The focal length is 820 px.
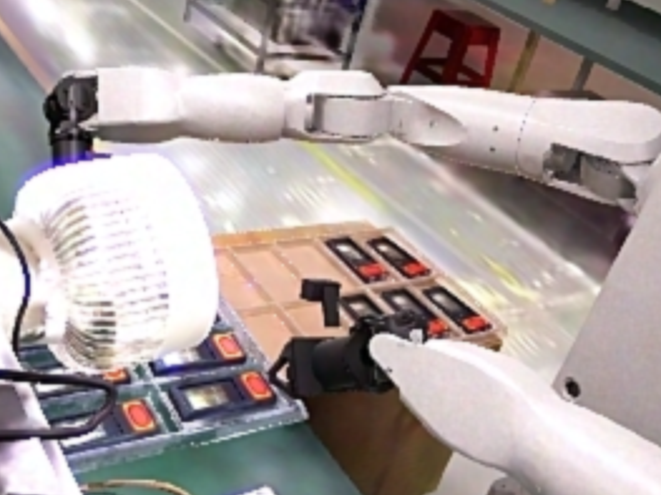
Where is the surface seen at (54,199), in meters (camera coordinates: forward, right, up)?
(0.533, -0.182, 0.031)

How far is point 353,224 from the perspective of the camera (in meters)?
1.57

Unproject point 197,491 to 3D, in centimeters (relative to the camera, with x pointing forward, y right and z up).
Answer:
(85.7, -14.3, -26.1)

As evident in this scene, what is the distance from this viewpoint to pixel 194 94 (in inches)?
48.13

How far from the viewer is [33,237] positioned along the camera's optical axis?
534 mm

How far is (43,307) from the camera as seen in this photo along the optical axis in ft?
1.74

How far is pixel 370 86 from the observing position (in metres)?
1.28

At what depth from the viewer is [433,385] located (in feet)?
2.58

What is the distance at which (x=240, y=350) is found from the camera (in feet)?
3.46

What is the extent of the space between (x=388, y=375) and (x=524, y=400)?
14.1 cm

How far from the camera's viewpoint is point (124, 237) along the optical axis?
531 millimetres
